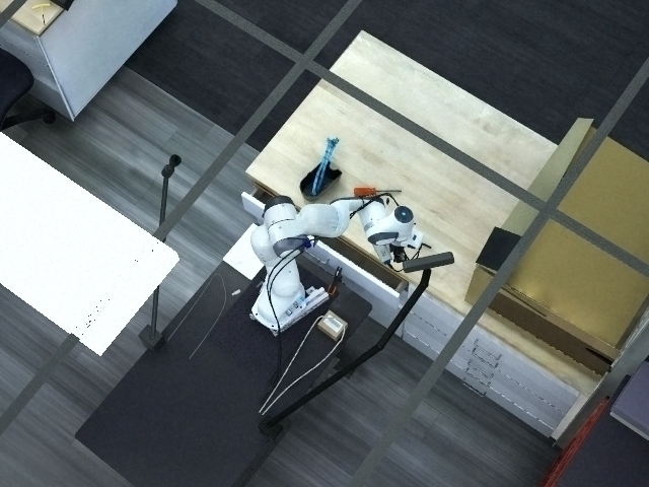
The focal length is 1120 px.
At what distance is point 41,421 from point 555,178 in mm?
2516

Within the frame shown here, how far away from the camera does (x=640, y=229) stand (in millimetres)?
4057

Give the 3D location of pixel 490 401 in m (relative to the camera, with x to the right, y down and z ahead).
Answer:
(0.738, 0.702, 5.010)

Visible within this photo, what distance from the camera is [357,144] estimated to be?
14.947ft

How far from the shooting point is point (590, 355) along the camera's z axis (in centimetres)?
404.3

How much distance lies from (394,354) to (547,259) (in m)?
1.276

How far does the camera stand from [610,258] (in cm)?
401.3

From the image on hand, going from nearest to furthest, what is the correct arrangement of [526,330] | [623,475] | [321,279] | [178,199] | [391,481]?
[623,475]
[526,330]
[321,279]
[391,481]
[178,199]

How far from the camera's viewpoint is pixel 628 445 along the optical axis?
3.625 m

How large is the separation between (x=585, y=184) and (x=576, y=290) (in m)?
0.417

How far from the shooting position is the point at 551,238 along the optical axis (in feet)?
13.230

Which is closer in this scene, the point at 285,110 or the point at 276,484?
the point at 276,484

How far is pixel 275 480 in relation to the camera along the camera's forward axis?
4894 mm

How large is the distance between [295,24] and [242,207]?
1058mm

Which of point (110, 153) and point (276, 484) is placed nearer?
point (276, 484)

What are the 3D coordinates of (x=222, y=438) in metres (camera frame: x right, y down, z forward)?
(-0.385, 0.737, 4.247)

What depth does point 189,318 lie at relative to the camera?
4432 millimetres
